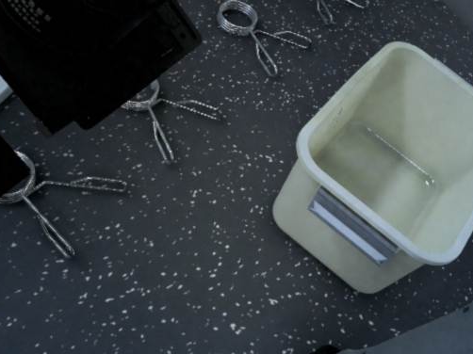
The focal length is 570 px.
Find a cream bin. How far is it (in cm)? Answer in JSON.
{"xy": [341, 188], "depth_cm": 54.4}
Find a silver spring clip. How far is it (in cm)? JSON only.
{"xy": [11, 199], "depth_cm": 57.2}
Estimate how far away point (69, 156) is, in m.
0.631
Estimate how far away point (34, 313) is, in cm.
53.0
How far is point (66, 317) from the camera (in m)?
0.538
